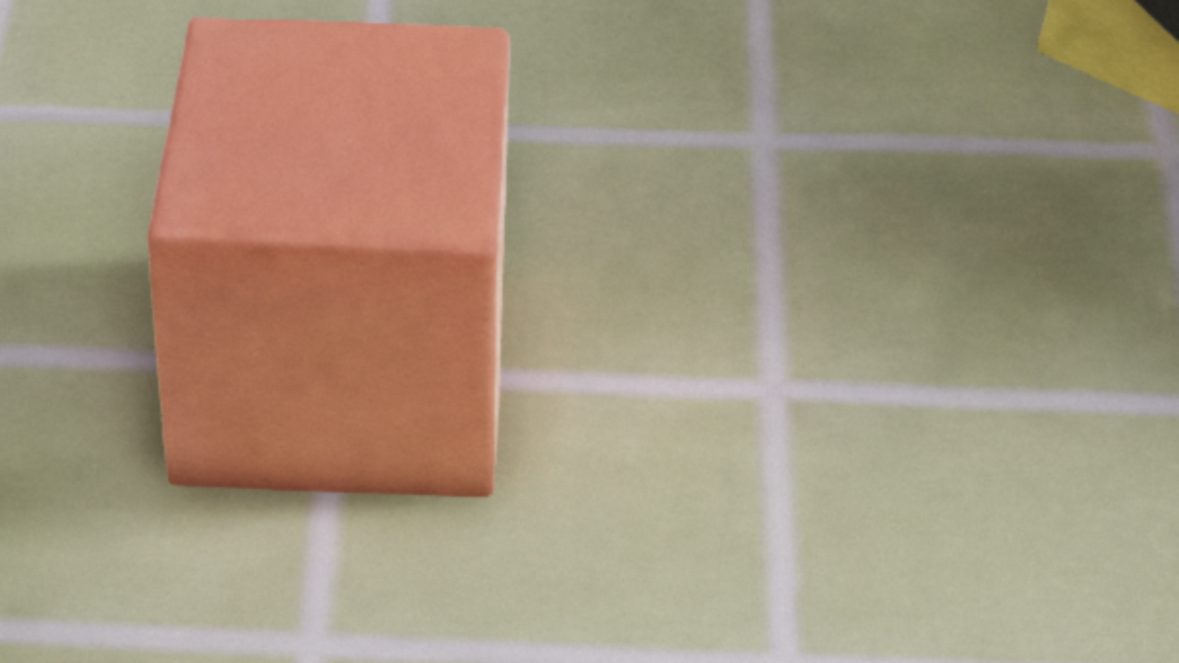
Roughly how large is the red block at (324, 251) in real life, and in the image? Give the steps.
Actual span ≈ 4.9 cm
Opposite edges: (317, 490), (332, 21)
Apparent span = √((332 - 317)² + (490 - 21)²) = 469 px
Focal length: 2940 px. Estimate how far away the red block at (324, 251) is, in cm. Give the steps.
Distance from the camera = focal length · actual span / apparent span = 2940 · 4.9 / 469 = 30.7 cm
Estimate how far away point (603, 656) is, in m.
0.293
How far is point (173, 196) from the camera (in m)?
0.288
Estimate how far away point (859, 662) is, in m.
0.292
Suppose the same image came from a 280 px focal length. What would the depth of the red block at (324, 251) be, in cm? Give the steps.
Distance from the camera = focal length · actual span / apparent span = 280 · 4.9 / 469 = 2.9 cm
